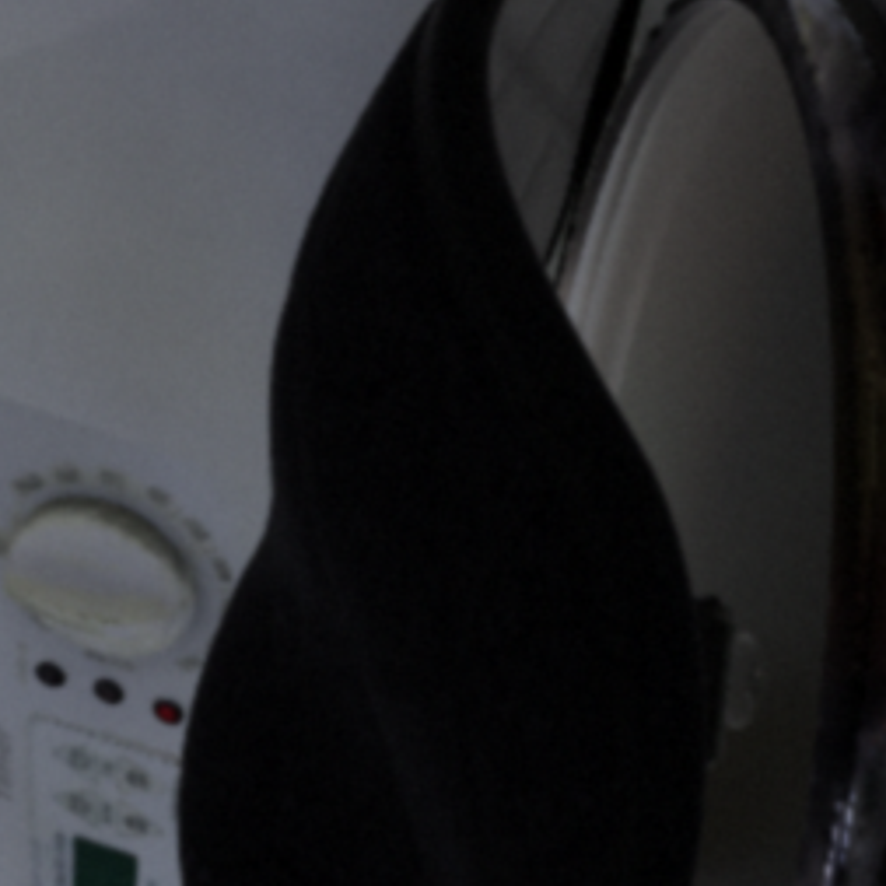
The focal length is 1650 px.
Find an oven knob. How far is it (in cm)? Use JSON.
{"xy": [103, 572], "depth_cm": 41.6}
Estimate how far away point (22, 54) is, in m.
0.341
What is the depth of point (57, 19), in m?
0.333
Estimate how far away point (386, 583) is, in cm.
15.8
